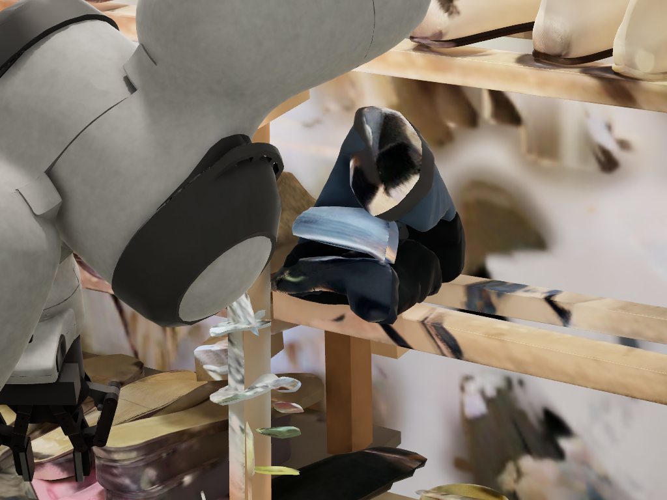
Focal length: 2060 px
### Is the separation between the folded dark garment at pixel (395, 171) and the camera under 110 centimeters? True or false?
False.

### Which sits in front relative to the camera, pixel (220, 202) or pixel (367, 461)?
Pixel (220, 202).

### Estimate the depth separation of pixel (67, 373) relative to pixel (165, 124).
About 59.3 centimeters.

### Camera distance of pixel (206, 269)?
About 112.8 centimeters.

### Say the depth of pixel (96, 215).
About 113.6 centimeters.

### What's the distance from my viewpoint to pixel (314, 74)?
About 116.0 centimeters.

